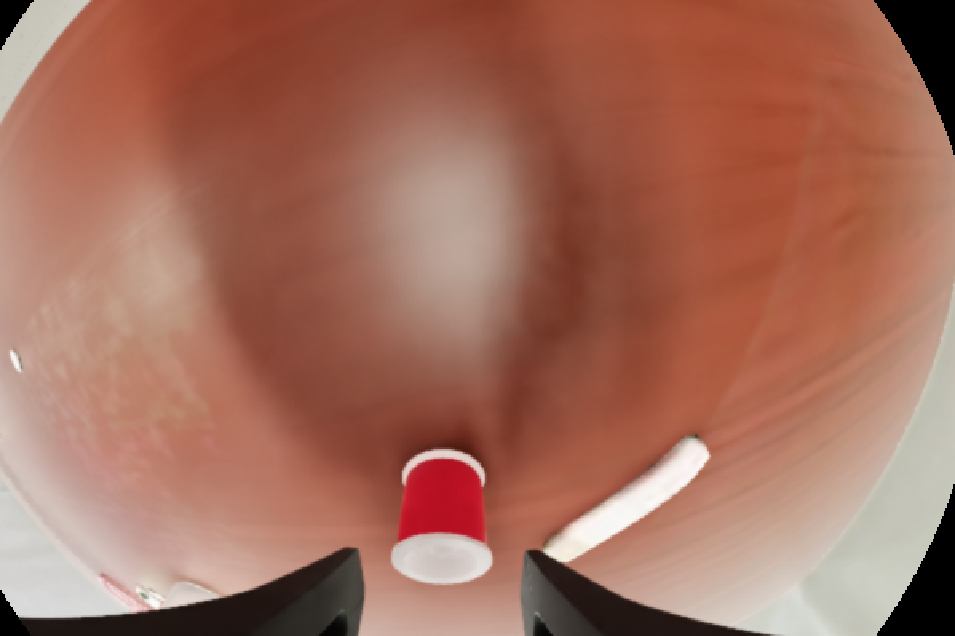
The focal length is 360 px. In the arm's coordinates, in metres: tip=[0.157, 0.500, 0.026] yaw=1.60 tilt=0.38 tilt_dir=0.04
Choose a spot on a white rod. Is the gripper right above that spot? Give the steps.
White rod: at (690, 459)
Going straight down, the gripper lands at: (444, 472)
Offset right in the image ≈ 0.074 m
Offset up in the image ≈ 0.002 m
Image right, in the arm's axes = (cos(yaw), sin(yaw)) = (cos(1.60), sin(1.60)) = (-0.029, 1.000)
Image up, in the arm's axes = (-sin(yaw), cos(yaw)) = (-1.000, -0.029)
Move = offset right · image right + offset up · image up = 0.074 · (-0.029, 1.000) + 0.002 · (-1.000, -0.029) = (-0.004, 0.074) m
New position = tip + move = (0.157, 0.500) + (-0.004, 0.074) = (0.153, 0.574) m
Length of the move = √((-0.004)² + 0.074²) = 0.074 m
Lined up (within 0.02 m)? 0.074 ≥ 0.02, so no
